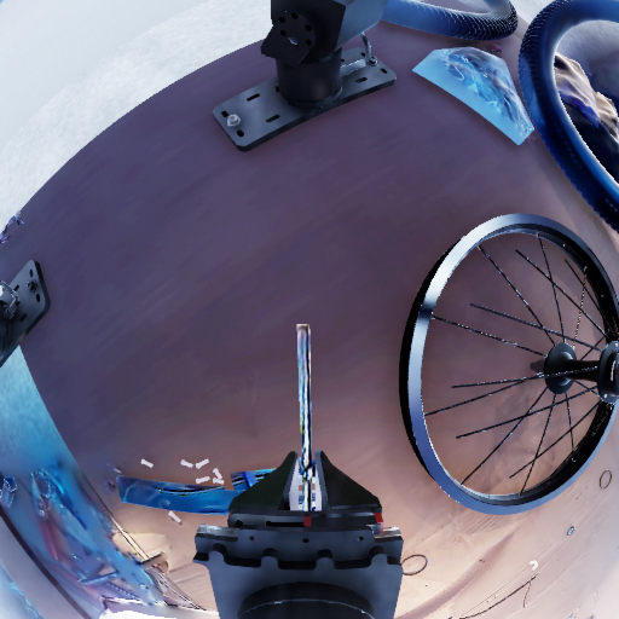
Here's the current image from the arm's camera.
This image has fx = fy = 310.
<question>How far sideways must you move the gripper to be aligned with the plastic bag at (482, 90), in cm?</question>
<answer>right 20.7 centimeters</answer>
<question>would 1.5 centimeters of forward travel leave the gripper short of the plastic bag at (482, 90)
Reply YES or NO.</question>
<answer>YES</answer>
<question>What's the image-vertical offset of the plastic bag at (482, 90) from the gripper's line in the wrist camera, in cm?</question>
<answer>up 37.1 centimeters</answer>
